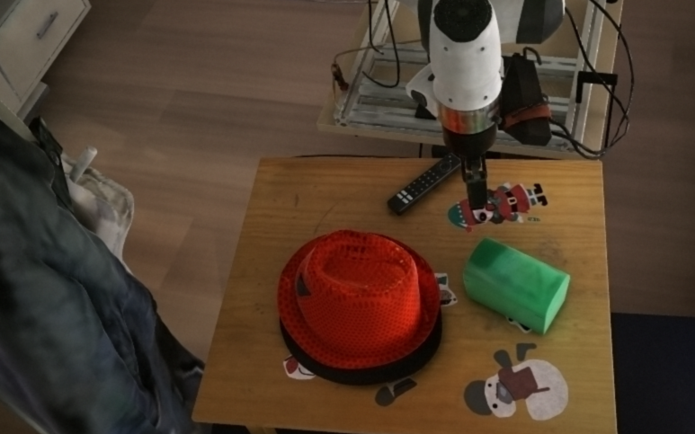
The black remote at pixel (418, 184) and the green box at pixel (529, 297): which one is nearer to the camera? green box
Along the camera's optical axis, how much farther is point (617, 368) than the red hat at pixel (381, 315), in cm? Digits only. 55.8
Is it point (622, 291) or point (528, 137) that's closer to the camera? point (528, 137)
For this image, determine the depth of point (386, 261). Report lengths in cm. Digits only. 115.9
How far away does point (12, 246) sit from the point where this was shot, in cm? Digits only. 102.8
